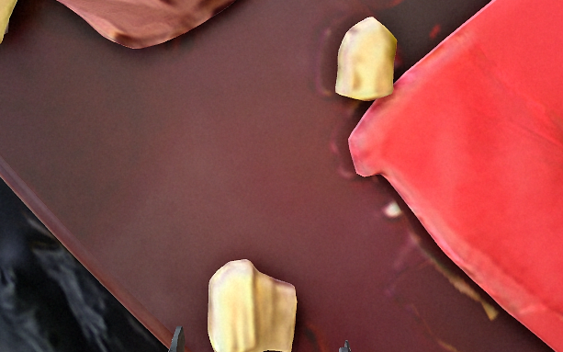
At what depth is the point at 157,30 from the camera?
16.1 centimetres

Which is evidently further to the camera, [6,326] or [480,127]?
[6,326]

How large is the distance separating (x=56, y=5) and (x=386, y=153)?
97mm

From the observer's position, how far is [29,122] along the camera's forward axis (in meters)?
0.166

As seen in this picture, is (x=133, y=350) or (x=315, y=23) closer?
(x=315, y=23)

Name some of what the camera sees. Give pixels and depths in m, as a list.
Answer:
- small pale yellow chunk (358, 48): 0.159 m

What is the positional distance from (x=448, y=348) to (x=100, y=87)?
0.393 ft

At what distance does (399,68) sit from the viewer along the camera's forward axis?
16.6 cm

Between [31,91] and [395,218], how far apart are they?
0.105 metres

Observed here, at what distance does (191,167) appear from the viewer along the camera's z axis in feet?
0.549

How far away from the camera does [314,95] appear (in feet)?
0.546

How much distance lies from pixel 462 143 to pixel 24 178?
118mm

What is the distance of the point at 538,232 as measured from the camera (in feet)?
0.526

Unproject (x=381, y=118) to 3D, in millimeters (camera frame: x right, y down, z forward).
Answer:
(26, -15, 161)

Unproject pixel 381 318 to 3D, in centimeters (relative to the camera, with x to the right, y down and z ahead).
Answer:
(2.8, 4.0, 17.0)

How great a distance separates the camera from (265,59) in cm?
16.6

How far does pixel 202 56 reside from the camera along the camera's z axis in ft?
0.544

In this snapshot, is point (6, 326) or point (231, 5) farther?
point (6, 326)
